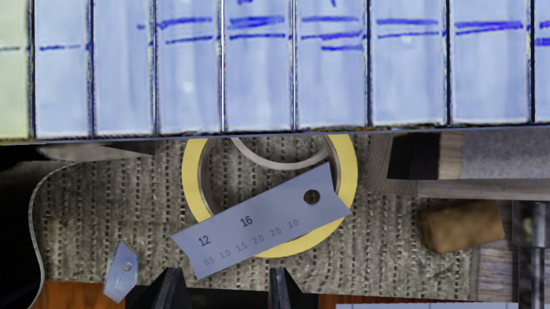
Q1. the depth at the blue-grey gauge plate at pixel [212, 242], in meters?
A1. 0.160 meters

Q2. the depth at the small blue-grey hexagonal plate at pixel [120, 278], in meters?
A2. 0.179 meters

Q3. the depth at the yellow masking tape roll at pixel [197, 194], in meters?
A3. 0.156 meters

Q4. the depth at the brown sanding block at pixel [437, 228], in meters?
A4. 0.166 meters

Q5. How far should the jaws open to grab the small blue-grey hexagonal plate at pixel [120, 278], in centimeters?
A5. 2.1 centimeters

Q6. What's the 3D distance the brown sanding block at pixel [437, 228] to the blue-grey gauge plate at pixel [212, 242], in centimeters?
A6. 13.6 centimeters

